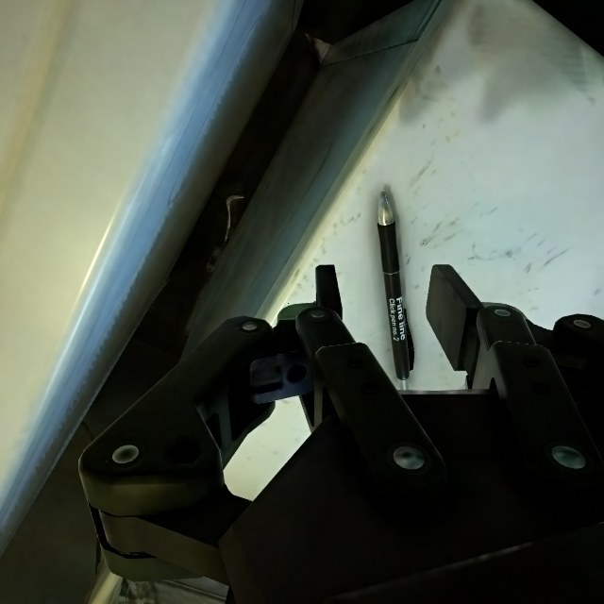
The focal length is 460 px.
Input: How far does the point at (228, 459) sit from the black pen at (403, 347)? (in mm)
Output: 226
Input: How much is the distance from the point at (192, 440) to the point at (501, 109)? (in mm)
Output: 262
Input: So how far away from us is the black pen at (403, 347) in this picture? (in mm)
Output: 320
Input: Let me know the depth of the point at (455, 275). (in mm)
Output: 155
Input: Please report the distance between the lens and the point at (287, 529). (in mm)
Output: 69
Input: By how much does the camera's distance to the point at (501, 109) exceed its distance to the point at (354, 472)? (in mm)
Output: 186
Input: Distance from camera: which is greater, the point at (280, 69) or the point at (192, 440)?
Output: point at (280, 69)
